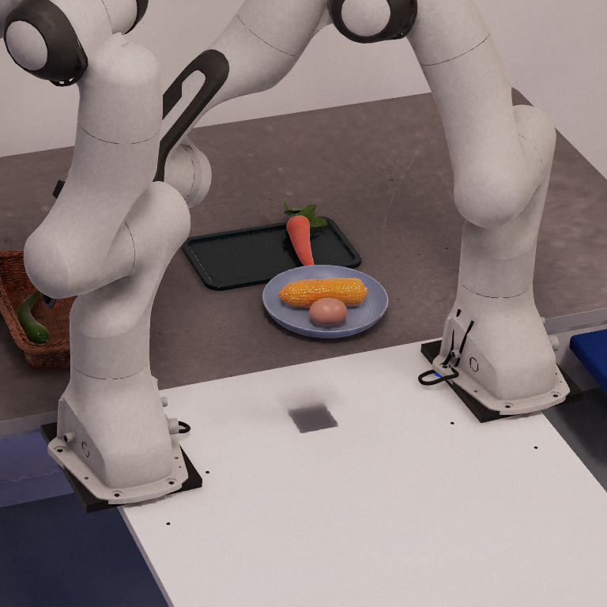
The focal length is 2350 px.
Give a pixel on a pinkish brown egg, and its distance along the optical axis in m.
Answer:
(322, 311), 3.621 m

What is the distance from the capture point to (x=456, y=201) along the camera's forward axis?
3324mm

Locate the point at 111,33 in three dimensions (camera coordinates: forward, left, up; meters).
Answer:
(2.997, 0.246, 0.345)

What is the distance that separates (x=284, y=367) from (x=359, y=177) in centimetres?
61.7

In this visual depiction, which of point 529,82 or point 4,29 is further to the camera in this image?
point 529,82

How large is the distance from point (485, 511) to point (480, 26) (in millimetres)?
679

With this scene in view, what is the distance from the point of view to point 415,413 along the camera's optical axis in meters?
3.457

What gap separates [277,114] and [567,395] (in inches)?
39.72

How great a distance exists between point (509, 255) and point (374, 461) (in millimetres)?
363

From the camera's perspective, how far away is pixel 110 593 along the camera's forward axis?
4268mm

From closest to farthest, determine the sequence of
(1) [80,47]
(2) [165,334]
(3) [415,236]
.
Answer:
1. (1) [80,47]
2. (2) [165,334]
3. (3) [415,236]

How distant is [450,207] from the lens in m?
3.987

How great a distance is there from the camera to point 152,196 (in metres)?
3.181

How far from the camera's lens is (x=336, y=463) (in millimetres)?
3345

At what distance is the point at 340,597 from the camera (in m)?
3.092

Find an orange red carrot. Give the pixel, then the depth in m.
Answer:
(296, 228), 3.843 m

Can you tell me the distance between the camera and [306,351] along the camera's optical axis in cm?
359.6

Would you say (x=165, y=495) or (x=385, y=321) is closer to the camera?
(x=165, y=495)

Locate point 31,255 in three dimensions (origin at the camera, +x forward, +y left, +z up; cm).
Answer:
(310.1, 36.0, 6.3)
